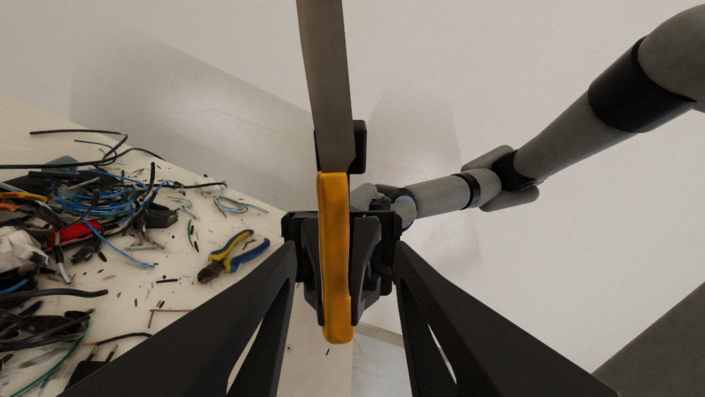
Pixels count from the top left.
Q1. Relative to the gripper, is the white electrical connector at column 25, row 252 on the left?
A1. yes

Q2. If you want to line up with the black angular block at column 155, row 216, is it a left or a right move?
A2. left

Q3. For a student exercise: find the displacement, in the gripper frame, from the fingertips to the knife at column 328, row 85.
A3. left by 0.6 cm; up by 6.3 cm; forward by 2.2 cm

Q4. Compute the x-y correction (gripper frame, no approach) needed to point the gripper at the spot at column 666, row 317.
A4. right by 30.1 cm; down by 15.0 cm

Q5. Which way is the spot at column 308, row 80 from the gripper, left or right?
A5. left

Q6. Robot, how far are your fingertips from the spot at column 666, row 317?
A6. approx. 34.3 cm

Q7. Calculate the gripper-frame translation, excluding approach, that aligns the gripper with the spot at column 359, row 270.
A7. right by 0.7 cm; down by 4.2 cm

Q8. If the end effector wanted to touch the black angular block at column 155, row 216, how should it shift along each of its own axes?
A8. left by 29.3 cm; down by 15.8 cm; forward by 25.2 cm

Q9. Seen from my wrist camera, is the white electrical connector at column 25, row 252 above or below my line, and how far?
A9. down by 10.0 cm

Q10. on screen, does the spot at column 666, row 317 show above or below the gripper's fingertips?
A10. below

